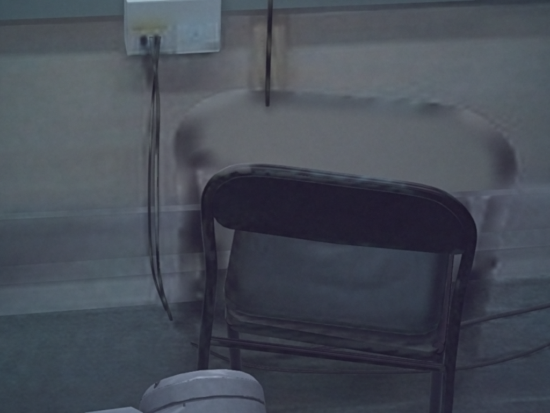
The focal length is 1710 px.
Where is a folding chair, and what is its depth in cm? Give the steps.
Position in the image: (361, 280)
Endpoints: (205, 265), (463, 303)
Size in the image = sqrt((463 - 205)^2 + (303 - 265)^2) = 261 px
Real size ≈ 42.2 cm
Distance from the camera = focal length * real size / size in the image = 1710 * 42.2 / 261 = 276.5 cm
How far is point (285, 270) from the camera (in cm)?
293.5
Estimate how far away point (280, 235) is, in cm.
272.0
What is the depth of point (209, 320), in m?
2.857
